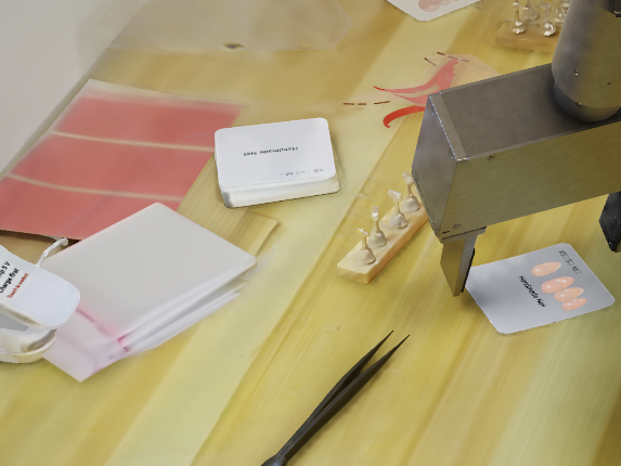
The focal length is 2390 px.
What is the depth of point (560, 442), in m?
1.291
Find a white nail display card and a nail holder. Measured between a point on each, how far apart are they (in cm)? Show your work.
White nail display card: pixel (534, 300), depth ~ 140.4 cm
Nail holder: pixel (402, 222), depth ~ 146.5 cm
Offset in the image plane ~ 9.1 cm
Depth offset = 146.5 - 140.4 = 6.1 cm
Total distance = sqrt(offset in the image plane**2 + depth offset**2) = sqrt(9.1**2 + 6.1**2) = 11.0 cm
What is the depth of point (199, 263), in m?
1.447
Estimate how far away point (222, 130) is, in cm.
157.0
